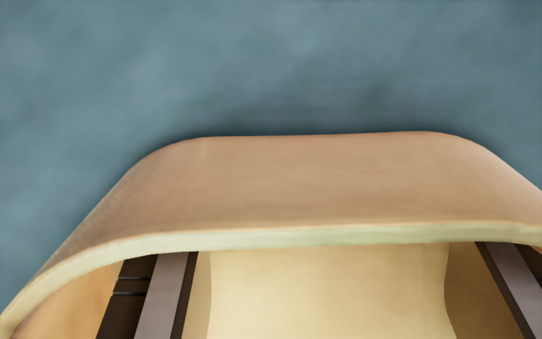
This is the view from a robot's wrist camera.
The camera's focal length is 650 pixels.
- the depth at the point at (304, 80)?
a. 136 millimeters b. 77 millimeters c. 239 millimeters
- a.
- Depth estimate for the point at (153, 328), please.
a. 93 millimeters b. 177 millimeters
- a.
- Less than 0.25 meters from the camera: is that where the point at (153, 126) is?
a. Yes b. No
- a.
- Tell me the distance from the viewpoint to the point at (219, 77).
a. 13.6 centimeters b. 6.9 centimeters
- a.
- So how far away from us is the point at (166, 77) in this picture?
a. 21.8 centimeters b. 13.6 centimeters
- b.
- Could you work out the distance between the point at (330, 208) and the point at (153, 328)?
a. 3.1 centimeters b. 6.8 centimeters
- a.
